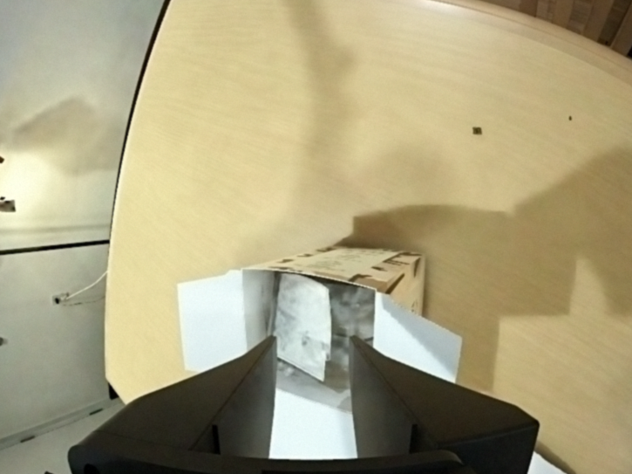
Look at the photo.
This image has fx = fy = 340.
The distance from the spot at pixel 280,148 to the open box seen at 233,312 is 162 mm.
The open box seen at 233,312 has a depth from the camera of 188 mm.
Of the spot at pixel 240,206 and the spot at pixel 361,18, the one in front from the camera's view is the spot at pixel 361,18.
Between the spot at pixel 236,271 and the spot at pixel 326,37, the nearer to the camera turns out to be the spot at pixel 236,271.
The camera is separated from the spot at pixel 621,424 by 158 mm.
